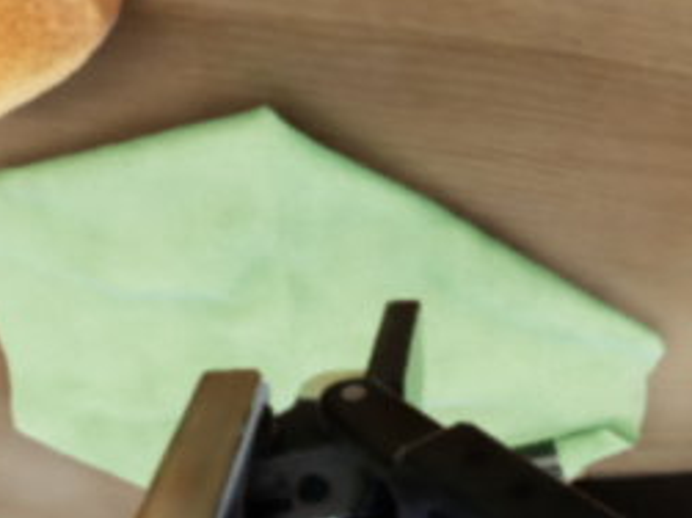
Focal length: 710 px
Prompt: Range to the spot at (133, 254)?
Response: 264 millimetres

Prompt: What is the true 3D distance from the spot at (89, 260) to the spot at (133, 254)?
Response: 22 millimetres

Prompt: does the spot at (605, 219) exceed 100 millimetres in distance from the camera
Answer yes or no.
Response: yes

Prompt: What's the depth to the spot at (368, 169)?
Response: 238 millimetres

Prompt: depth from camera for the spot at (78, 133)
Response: 250 millimetres

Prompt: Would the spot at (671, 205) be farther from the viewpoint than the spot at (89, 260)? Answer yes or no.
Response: no

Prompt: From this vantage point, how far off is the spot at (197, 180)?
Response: 240 millimetres

